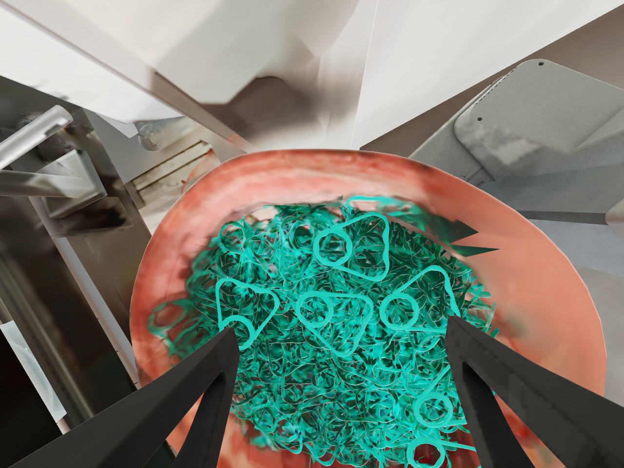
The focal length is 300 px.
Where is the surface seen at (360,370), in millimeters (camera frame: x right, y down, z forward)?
(46, 131, 293)

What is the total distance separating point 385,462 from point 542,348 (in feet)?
0.681

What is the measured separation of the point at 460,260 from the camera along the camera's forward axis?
0.837 feet

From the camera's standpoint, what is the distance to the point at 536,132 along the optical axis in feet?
2.215

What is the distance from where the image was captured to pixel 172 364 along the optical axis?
0.318 m

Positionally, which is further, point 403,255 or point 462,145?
point 462,145

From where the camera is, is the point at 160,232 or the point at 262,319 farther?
the point at 262,319

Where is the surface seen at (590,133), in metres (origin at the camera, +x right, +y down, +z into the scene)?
(0.572, -0.206, 0.626)

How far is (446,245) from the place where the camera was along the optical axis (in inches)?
9.65

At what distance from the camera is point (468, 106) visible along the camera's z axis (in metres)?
0.856

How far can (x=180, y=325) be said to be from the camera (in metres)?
0.315

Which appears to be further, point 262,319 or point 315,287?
point 262,319

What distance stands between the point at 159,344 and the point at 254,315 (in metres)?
0.098

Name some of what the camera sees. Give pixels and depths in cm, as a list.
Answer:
- green carry ring [348,239]: 25.5 cm
- red container [556,337]: 21.8 cm

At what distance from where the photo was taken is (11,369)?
0.604 ft

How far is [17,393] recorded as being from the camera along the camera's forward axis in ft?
0.595

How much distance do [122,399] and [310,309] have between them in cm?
21.7

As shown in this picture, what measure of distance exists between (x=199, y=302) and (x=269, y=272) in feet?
0.335
